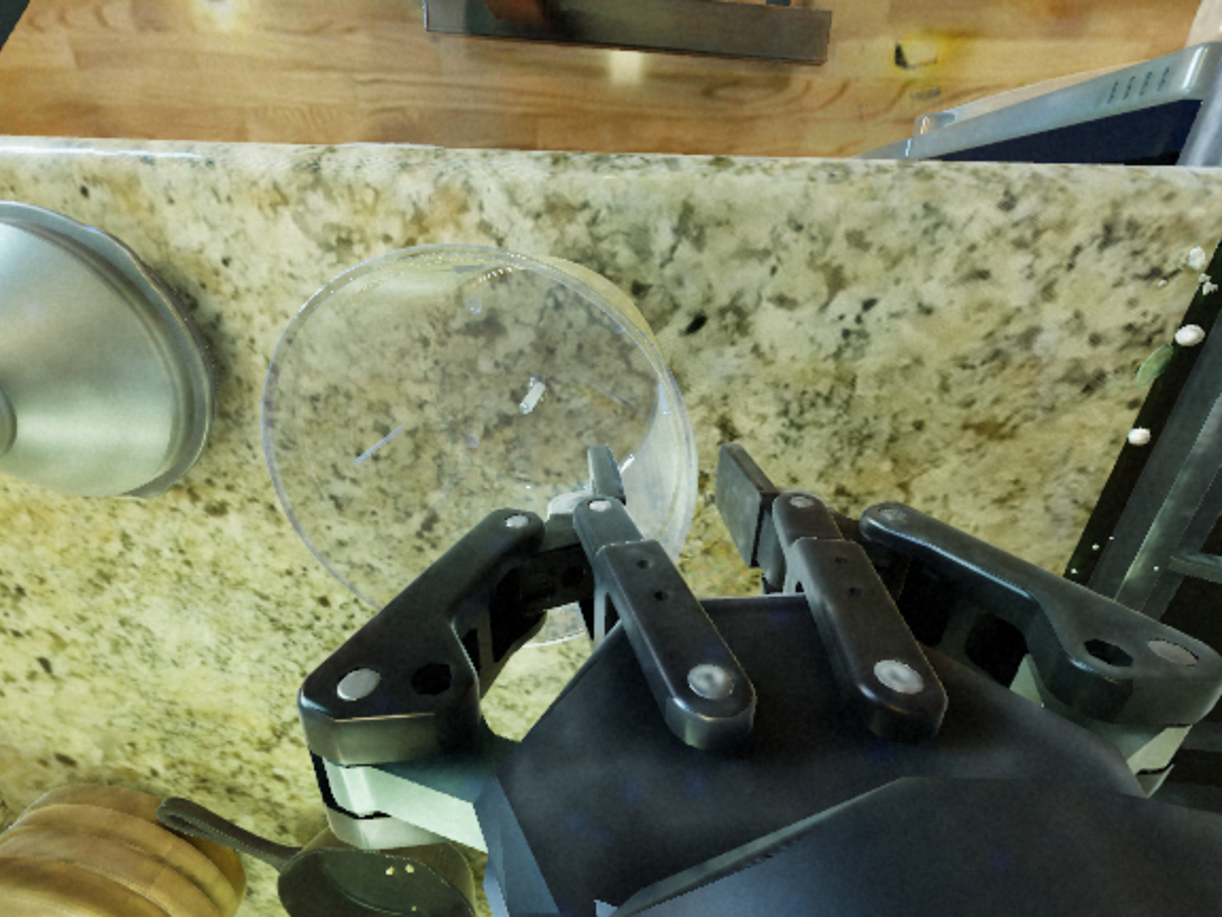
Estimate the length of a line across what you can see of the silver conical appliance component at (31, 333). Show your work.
Physical size: about 11.2 cm
Endpoints: (6, 475), (53, 210)
Size in pixels = sqrt((53 - 6)^2 + (475 - 210)^2) = 269 px
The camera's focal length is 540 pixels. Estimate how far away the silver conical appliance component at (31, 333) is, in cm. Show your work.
Depth = focal length * physical size / size in pixels = 540 * 11.2 / 269 = 22.5 cm
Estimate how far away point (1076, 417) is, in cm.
24.5
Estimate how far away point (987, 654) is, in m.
0.107
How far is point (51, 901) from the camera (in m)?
0.356
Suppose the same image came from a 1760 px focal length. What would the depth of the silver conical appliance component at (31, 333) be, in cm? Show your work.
Depth = focal length * physical size / size in pixels = 1760 * 11.2 / 269 = 73.3 cm
